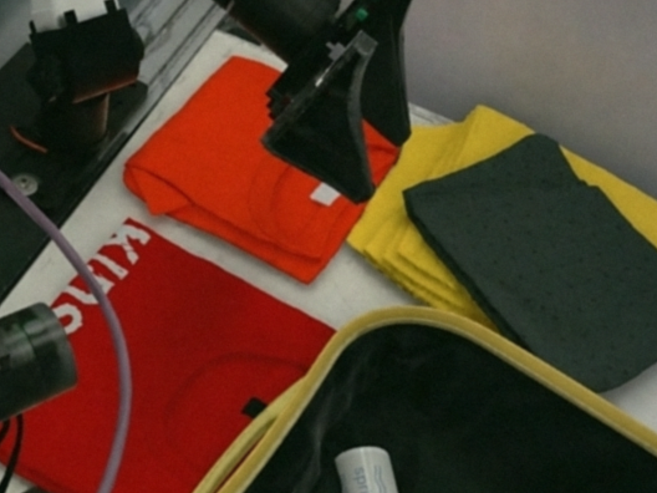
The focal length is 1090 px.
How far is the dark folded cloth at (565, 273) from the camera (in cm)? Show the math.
Real span ≈ 25.0 cm
Endpoints: (459, 169), (656, 363)
Span in the image = √((656 − 459)² + (363 − 169)²) = 276 px
Depth = focal length × real span / span in the image = 1090 × 25.0 / 276 = 98.7 cm
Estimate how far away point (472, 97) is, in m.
1.18
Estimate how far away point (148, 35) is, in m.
1.17
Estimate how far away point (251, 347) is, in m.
0.91
